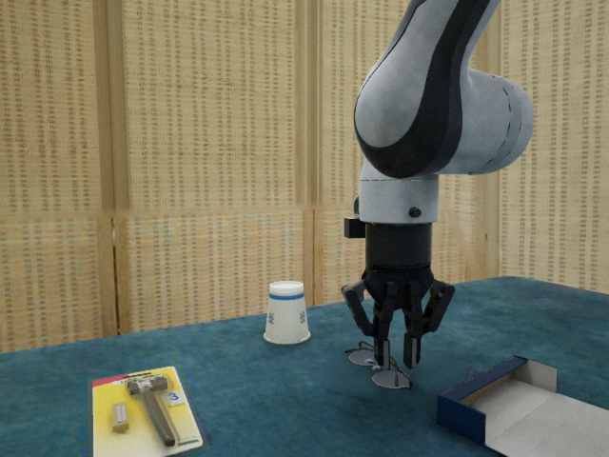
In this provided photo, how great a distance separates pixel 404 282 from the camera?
48.8cm

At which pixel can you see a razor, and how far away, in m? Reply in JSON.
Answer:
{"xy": [159, 421], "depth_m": 0.390}

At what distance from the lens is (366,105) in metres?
0.343

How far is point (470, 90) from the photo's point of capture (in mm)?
326

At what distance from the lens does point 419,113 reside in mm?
313

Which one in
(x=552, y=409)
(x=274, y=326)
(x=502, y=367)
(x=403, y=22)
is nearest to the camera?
(x=403, y=22)

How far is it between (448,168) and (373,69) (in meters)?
0.104

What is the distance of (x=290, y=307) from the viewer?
2.086 feet

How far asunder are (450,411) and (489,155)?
240mm

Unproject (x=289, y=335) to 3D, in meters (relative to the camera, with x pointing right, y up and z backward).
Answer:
(-0.022, -0.159, -0.635)

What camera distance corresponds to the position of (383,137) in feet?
1.093

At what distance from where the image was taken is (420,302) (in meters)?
0.486

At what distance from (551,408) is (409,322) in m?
0.165

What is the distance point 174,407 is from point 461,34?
1.411ft

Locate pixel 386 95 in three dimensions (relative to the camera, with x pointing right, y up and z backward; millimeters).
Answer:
(63, 102, -327)

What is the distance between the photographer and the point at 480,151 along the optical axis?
0.360 metres

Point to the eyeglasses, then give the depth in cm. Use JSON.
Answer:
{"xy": [363, 354], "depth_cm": 58.7}

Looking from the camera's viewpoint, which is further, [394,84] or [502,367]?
[502,367]

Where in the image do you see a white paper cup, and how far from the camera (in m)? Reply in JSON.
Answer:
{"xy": [288, 316], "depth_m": 0.635}

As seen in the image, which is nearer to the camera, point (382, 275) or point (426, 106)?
point (426, 106)
